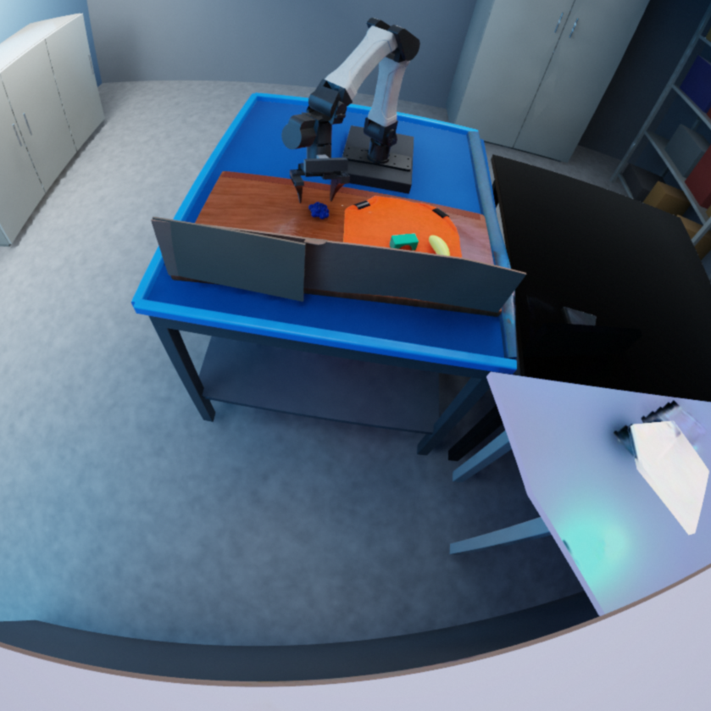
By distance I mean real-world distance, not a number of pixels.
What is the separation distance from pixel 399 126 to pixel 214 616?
5.782ft

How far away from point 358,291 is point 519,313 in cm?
40.6

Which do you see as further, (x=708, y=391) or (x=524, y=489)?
(x=524, y=489)

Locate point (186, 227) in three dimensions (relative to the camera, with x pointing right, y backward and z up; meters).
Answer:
(-0.327, -0.762, 0.242)

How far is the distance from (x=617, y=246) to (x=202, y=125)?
246.7 centimetres

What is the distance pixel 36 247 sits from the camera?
178.6 cm

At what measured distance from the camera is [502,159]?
134.2cm

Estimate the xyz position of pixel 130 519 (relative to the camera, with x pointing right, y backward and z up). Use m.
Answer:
(-0.781, -1.293, -0.574)

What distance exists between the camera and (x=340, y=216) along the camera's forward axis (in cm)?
104.9

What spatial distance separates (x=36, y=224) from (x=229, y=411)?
5.299ft

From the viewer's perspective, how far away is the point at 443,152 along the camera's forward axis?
1298mm

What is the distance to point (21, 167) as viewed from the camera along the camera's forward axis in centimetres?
164.0

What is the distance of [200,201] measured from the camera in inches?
41.73

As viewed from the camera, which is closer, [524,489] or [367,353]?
[367,353]

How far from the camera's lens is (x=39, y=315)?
5.278 feet

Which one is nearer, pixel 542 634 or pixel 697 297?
pixel 542 634

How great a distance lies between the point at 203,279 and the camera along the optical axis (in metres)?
0.899
